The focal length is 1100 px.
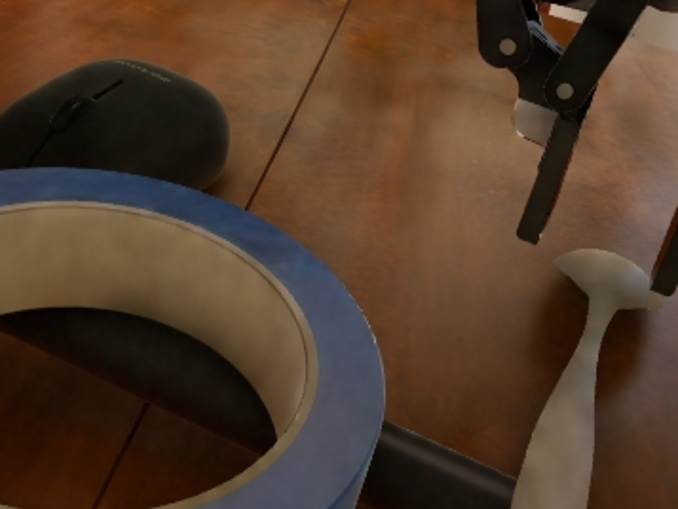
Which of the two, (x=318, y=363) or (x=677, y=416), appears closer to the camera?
(x=318, y=363)

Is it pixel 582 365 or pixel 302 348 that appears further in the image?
pixel 582 365

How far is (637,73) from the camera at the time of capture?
2.343ft

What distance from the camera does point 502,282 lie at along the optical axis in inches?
14.52

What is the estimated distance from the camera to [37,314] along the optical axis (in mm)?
243

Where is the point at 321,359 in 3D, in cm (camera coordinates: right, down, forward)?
(-0.3, 1.9, 20.3)

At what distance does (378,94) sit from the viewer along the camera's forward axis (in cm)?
52.5

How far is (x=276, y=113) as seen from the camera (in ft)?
1.520

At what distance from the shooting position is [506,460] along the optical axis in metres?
0.275

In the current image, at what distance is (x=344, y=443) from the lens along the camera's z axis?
18.8 cm

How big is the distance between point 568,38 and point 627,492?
0.531 meters

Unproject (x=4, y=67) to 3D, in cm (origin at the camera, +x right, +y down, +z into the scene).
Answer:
(-12.9, -7.3, 43.0)

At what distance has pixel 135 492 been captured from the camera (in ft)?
0.758

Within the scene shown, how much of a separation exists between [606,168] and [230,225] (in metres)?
0.320

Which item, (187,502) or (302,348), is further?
(302,348)

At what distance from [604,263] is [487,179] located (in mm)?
117

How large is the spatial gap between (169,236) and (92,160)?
0.102 metres
